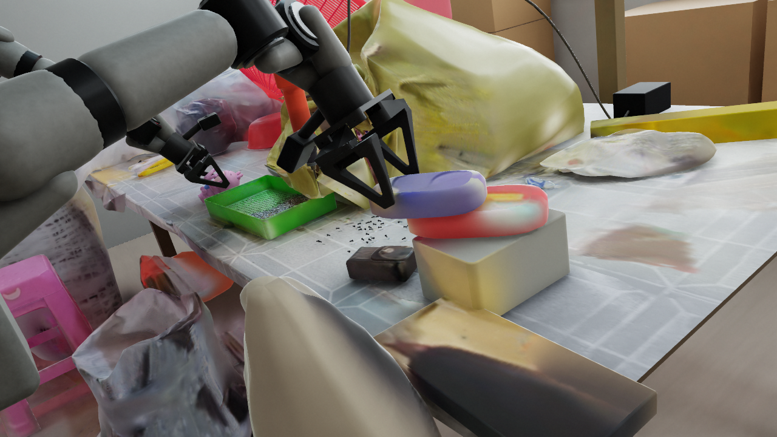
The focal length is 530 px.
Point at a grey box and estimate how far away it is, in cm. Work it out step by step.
Pixel: (511, 262)
Endpoints: (420, 284), (568, 252)
Span in the image = sqrt((568 - 420)**2 + (284 - 252)**2) = 151 px
Actual span ~ 16.6 cm
Depth = focal length * actual span / span in the image = 530 * 16.6 / 151 = 58.3 cm
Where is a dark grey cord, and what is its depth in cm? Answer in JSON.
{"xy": [550, 22], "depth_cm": 96.7}
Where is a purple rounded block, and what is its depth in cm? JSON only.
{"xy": [463, 199], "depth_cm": 53.5}
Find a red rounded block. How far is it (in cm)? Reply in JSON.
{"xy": [497, 206], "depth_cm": 54.6}
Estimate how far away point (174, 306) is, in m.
1.540
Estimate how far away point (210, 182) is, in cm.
109.4
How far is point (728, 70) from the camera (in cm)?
193.3
